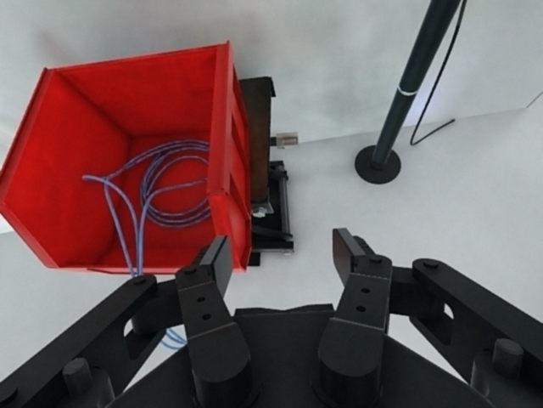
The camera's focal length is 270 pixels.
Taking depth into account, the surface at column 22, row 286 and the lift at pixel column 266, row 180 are 75.7 cm apart.
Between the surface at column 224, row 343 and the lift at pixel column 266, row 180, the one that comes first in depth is the surface at column 224, row 343.
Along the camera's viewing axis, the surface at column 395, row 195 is 64.5 cm out.
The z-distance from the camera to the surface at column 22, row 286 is 69.8 cm.
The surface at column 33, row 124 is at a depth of 28.3 cm.
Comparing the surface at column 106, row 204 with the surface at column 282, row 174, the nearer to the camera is the surface at column 106, row 204.
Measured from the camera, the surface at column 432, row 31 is 34.7 cm away.
